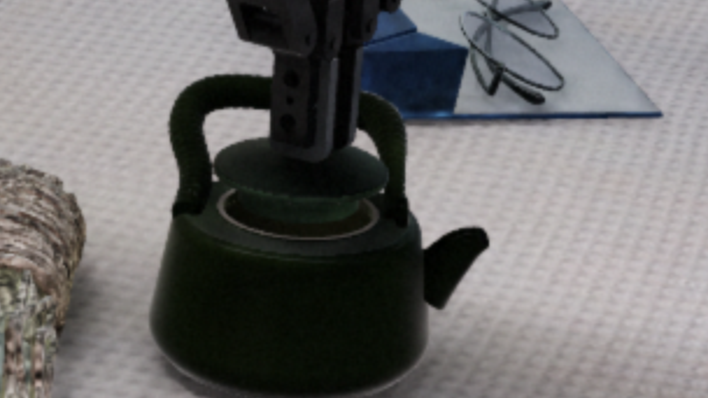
Q: Looking at this photo, what's the depth of the eyeglasses at column 497, row 3 in meters? Round it.
A: 1.7 meters from the camera.
Q: Looking at this photo, what's the depth of the point at column 273, row 357 in meters? Round it.
A: 1.3 meters from the camera.
Q: Looking at this photo, what's the depth of the point at column 541, row 394 in meters? Round it.
A: 1.3 meters from the camera.
Q: Looking at this photo, what's the depth of the dark green teapot lid at column 299, row 182 in meters? Round it.
A: 1.3 meters from the camera.
Q: Looking at this photo, what's the depth of the point at column 331, row 210 in meters? Round it.
A: 1.3 meters from the camera.
Q: Looking at this photo, what's the depth of the point at column 473, row 91 in meters? Round it.
A: 1.6 meters from the camera.
